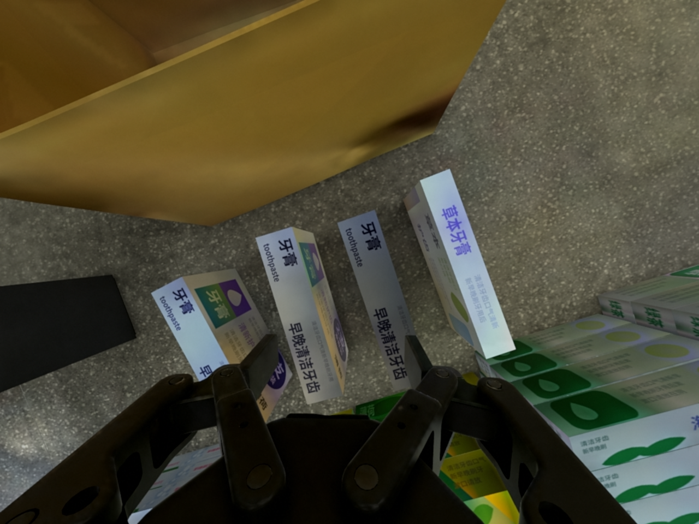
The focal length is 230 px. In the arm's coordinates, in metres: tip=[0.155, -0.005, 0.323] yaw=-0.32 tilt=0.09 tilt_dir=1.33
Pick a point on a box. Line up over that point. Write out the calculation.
Box: pixel (391, 326)
Where the gripper would land: (353, 282)
Error right in the image ≈ 0.052 m
Error up in the image ≈ -0.036 m
Image right, in the arm's axes = (cos(yaw), sin(yaw)) = (cos(-0.32), sin(-0.32)) = (0.949, -0.315)
Image up, in the arm's axes = (-sin(yaw), cos(yaw)) = (0.315, 0.949)
Move = error right × image right + error up × image up = 0.052 × (0.949, -0.315) + (-0.036) × (0.315, 0.949) = (0.038, -0.051) m
Target = tip + move = (0.155, -0.005) + (0.038, -0.051) = (0.193, -0.056) m
Distance to move = √(0.038² + (-0.051)²) = 0.064 m
Already lined up (within 0.02 m)? 0.064 ≥ 0.02, so no
